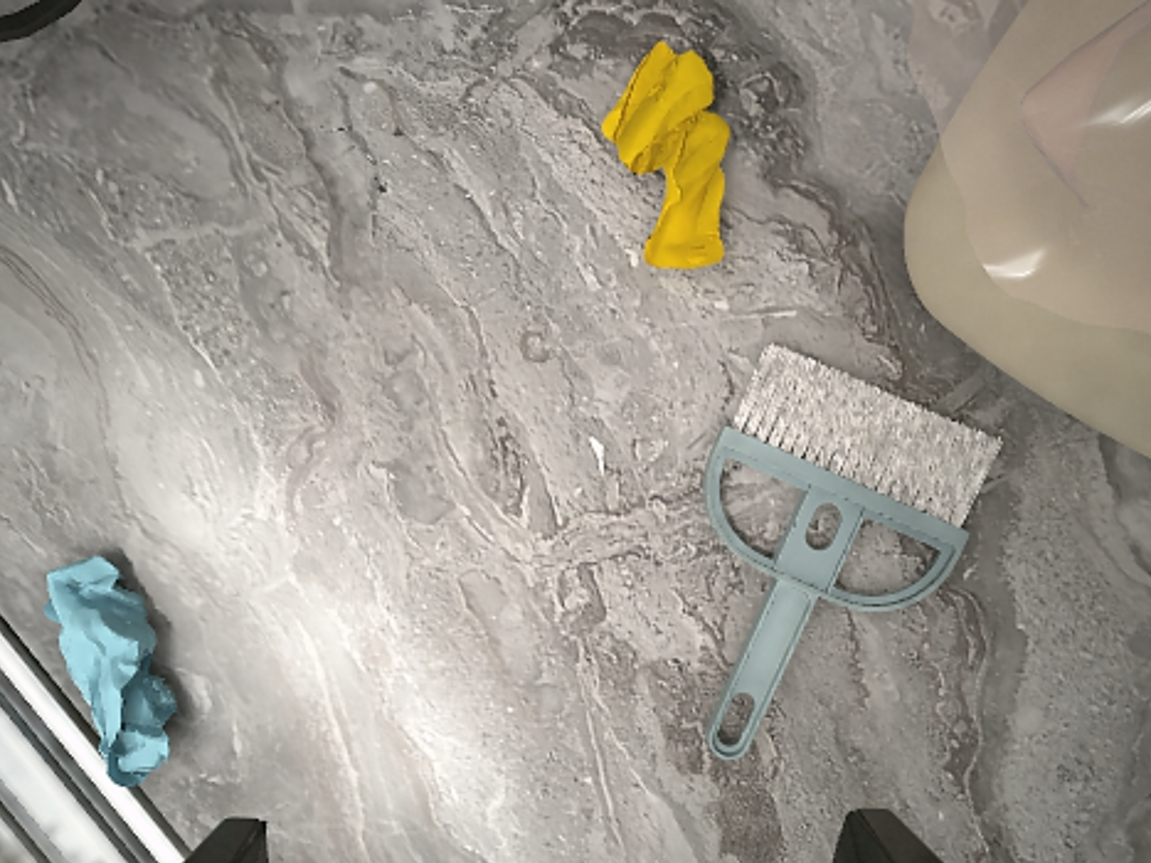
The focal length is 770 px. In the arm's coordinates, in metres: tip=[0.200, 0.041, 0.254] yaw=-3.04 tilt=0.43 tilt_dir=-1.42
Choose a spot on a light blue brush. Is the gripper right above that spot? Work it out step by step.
Light blue brush: at (777, 644)
Where the gripper would land: (550, 547)
Gap right in the picture ~ 0.092 m
Gap up in the picture ~ -0.038 m
Picture right, in the arm's axes = (cos(yaw), sin(yaw)) = (cos(-3.04), sin(-3.04)) = (-0.995, -0.101)
Picture up, in the arm's axes = (-sin(yaw), cos(yaw)) = (0.101, -0.995)
Move = gap right * picture right + gap up * picture up = 0.092 * (-0.995, -0.101) + (-0.038) * (0.101, -0.995) = (-0.095, 0.029) m
New position = tip + move = (0.200, 0.041) + (-0.095, 0.029) = (0.105, 0.070) m
Length of the move = sqrt((-0.095)**2 + 0.029**2) = 0.099 m
Lined up (within 0.02 m)? 0.099 >= 0.02, so no
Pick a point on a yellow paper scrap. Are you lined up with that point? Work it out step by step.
Yellow paper scrap: at (651, 112)
Where the gripper would land: (550, 547)
Gap right in the picture ~ 0.038 m
Gap up in the picture ~ 0.170 m
Picture right, in the arm's axes = (cos(yaw), sin(yaw)) = (cos(-3.04), sin(-3.04)) = (-0.995, -0.101)
Picture up, in the arm's axes = (-sin(yaw), cos(yaw)) = (0.101, -0.995)
Move = gap right * picture right + gap up * picture up = 0.038 * (-0.995, -0.101) + 0.170 * (0.101, -0.995) = (-0.021, -0.173) m
New position = tip + move = (0.200, 0.041) + (-0.021, -0.173) = (0.179, -0.132) m
Length of the move = sqrt((-0.021)**2 + (-0.173)**2) = 0.174 m
Lined up (within 0.02 m)? 0.174 >= 0.02, so no
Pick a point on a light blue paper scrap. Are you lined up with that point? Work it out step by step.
Light blue paper scrap: at (126, 713)
Where the gripper would land: (550, 547)
Gap right in the picture ~ -0.168 m
Gap up in the picture ~ -0.064 m
Picture right, in the arm's axes = (cos(yaw), sin(yaw)) = (cos(-3.04), sin(-3.04)) = (-0.995, -0.101)
Picture up, in the arm's axes = (-sin(yaw), cos(yaw)) = (0.101, -0.995)
Move = gap right * picture right + gap up * picture up = -0.168 * (-0.995, -0.101) + (-0.064) * (0.101, -0.995) = (0.161, 0.081) m
New position = tip + move = (0.200, 0.041) + (0.161, 0.081) = (0.361, 0.122) m
Length of the move = sqrt(0.161**2 + 0.081**2) = 0.180 m
Lined up (within 0.02 m)? 0.180 >= 0.02, so no
